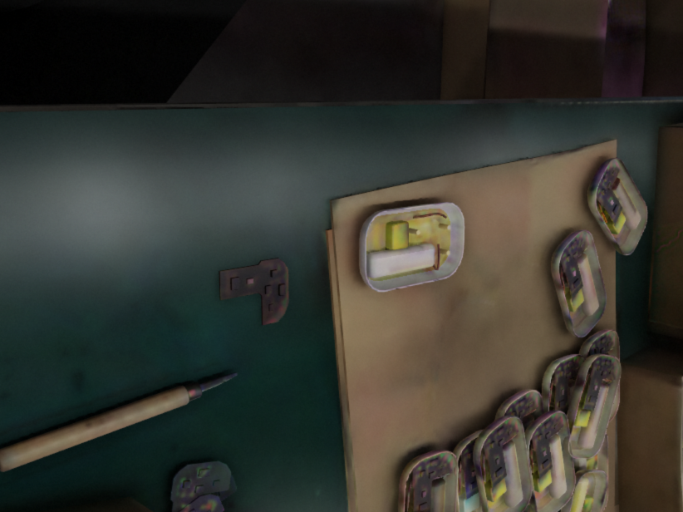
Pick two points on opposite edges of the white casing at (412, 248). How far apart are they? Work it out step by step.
True size: about 5.1 cm
Edge pixels: (407, 207), (417, 284)
Size in pixels = sqrt((417 - 407)^2 + (284 - 207)^2) = 78 px
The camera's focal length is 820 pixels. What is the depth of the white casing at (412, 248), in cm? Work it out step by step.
Distance from the camera = focal length * true size / size in pixels = 820 * 5.1 / 78 = 53.6 cm
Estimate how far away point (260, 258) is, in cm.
46.4
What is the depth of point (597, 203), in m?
0.655
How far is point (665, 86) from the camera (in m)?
1.716
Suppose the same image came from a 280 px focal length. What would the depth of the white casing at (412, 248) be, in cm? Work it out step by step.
Distance from the camera = focal length * true size / size in pixels = 280 * 5.1 / 78 = 18.3 cm
